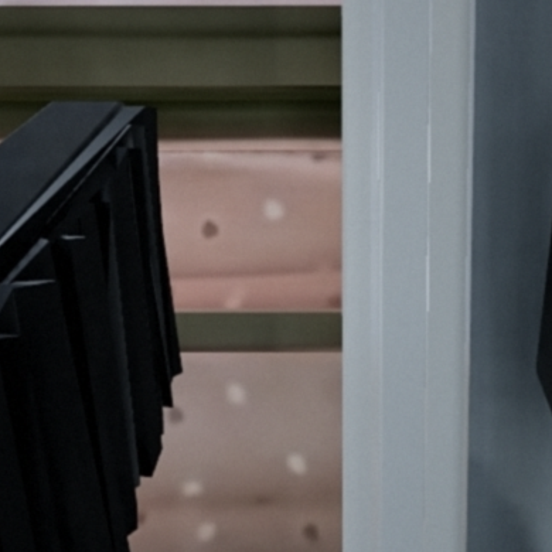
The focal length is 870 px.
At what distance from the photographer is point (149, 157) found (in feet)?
0.246

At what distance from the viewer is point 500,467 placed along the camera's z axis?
11.9cm

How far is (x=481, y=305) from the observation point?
0.118 metres

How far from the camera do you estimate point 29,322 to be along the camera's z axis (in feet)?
0.155

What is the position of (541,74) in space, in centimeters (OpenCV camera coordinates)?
(3.6, -2.7, 11.5)

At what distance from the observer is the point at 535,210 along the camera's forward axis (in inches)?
4.56

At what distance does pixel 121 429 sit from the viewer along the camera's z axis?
0.066 meters

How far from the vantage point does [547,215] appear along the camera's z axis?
0.116m

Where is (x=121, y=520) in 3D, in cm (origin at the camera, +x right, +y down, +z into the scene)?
(-1.1, 1.7, 6.3)

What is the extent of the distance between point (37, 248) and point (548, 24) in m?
0.086

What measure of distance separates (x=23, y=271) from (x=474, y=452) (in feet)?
0.281

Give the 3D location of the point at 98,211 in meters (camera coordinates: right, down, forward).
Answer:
(-0.012, -0.004, 0.062)

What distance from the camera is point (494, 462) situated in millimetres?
119

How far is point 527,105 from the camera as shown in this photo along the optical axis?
0.115m

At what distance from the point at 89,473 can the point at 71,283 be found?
0.013 m
